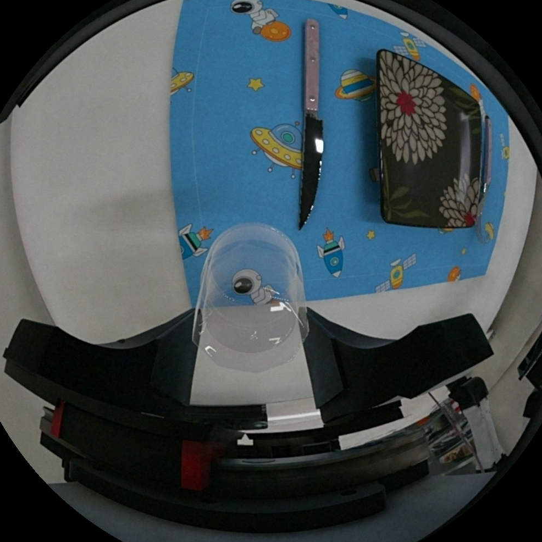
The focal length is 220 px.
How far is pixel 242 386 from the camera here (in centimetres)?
32.4

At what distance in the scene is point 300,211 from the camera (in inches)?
7.92

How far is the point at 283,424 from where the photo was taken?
0.421 m

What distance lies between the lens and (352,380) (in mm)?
66

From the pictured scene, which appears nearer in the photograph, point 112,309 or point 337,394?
point 337,394

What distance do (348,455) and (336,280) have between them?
0.233 meters

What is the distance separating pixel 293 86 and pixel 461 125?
23.5cm

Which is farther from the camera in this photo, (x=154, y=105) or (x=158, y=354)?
(x=154, y=105)

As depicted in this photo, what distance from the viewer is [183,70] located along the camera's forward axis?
4.93 inches

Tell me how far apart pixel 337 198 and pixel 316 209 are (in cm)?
2.5

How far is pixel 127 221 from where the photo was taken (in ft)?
0.611

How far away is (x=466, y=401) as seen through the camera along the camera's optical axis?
0.295m

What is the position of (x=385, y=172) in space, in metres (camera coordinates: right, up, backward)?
(0.111, 0.095, -0.172)

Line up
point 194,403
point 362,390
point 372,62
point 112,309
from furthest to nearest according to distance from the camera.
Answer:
point 194,403 → point 112,309 → point 372,62 → point 362,390

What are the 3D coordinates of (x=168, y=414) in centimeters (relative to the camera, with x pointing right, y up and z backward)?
(-5.0, -7.1, -8.1)

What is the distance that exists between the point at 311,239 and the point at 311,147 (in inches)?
3.71

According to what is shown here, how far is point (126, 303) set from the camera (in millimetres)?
229
